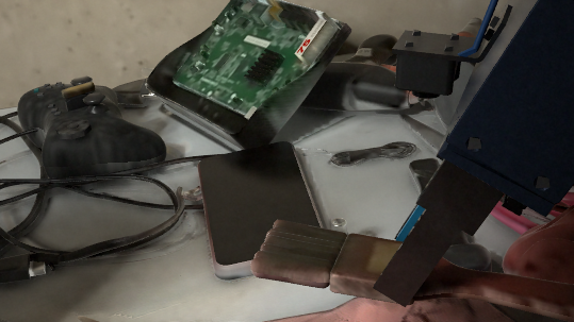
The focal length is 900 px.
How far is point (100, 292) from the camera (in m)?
0.592
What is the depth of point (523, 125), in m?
0.292
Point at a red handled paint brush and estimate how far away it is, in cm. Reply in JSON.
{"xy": [350, 265], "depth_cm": 42.0}
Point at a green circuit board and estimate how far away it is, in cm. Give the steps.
Location: (239, 65)
Edges: (221, 104), (292, 3)
Size in the image = √((292 - 221)² + (104 - 3)²) = 123 px
Real size ≈ 10.6 cm
Distance from the camera = focal length · real size / size in the image = 900 · 10.6 / 123 = 77.6 cm
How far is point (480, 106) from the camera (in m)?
0.294
